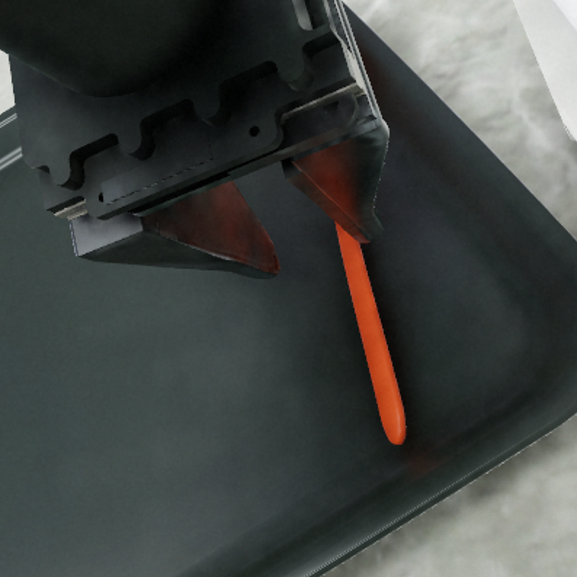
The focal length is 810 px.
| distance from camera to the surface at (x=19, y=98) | 19.1 cm |
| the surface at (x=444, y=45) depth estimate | 33.2 cm |
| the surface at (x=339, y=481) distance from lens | 25.5 cm |
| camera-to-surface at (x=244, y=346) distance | 28.7 cm |
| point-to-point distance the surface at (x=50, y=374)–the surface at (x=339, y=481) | 12.1 cm |
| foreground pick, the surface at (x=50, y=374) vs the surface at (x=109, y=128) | The surface at (x=109, y=128) |
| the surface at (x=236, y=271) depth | 24.7 cm |
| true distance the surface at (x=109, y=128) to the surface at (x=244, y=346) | 12.5 cm |
